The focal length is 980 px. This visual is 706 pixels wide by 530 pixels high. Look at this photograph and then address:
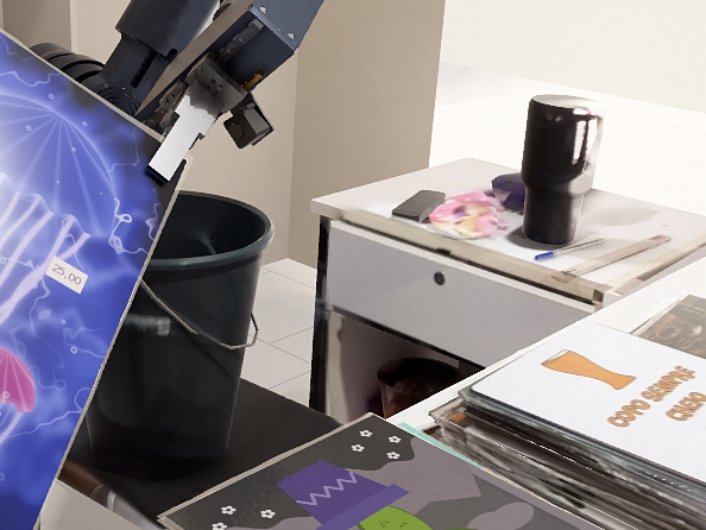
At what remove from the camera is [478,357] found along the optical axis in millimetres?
1443

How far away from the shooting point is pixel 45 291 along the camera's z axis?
56.5 centimetres

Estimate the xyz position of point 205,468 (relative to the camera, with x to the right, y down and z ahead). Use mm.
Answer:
(-207, 286, 1369)

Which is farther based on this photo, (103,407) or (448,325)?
(448,325)

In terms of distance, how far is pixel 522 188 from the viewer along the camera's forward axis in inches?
62.87

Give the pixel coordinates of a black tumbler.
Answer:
[555,159]

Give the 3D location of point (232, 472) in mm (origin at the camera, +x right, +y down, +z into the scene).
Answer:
(-169, 290, 1365)

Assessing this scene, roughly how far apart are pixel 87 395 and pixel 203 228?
89.4 cm

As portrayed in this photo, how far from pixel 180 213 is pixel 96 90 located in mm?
419

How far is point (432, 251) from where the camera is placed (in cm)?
146.2

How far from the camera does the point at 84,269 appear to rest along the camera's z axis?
58.7cm

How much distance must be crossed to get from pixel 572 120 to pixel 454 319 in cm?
33.6

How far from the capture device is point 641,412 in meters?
0.724

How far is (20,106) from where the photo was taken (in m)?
0.600

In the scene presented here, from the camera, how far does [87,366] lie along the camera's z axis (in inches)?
22.21

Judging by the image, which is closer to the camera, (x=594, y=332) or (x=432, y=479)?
(x=432, y=479)

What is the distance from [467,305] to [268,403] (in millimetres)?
366
